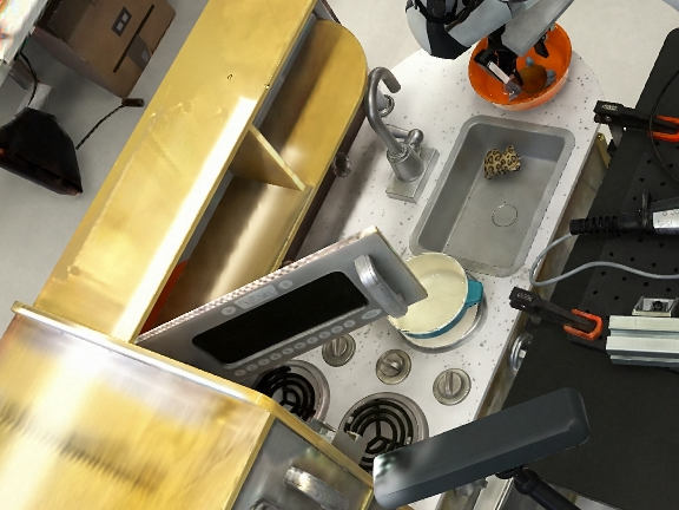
proximity winner the point at (618, 184) vs the sink near (514, 213) = point at (618, 184)
closer to viewer the tap spout near (381, 129) vs the microwave door near (258, 309) = microwave door
foreground pick, the point at (117, 223) vs the point at (125, 423) = point at (125, 423)
the point at (111, 455) depth from viewpoint (feet) = 3.6
the tap spout near (381, 129) / the microwave door near (258, 309) distance (feet) = 1.4
direct distance the point at (195, 437)–the sink near (514, 213) (feet) = 2.5
